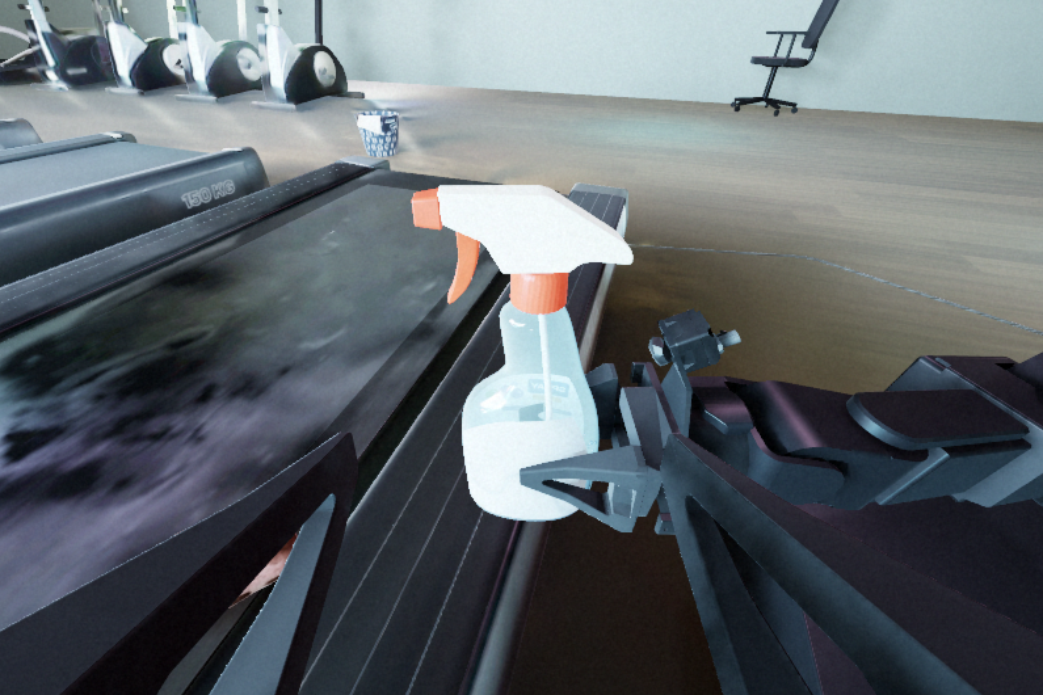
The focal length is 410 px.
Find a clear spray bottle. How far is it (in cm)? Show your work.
Position in the image: (550, 428)
Edge pixels: (463, 410), (596, 410)
Apparent size = 596 - 463 = 133 px
Real size: about 8.6 cm
Depth = focal length * real size / apparent size = 410 * 8.6 / 133 = 26.5 cm
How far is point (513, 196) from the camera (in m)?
0.19
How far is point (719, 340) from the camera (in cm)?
23.3
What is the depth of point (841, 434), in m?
0.26
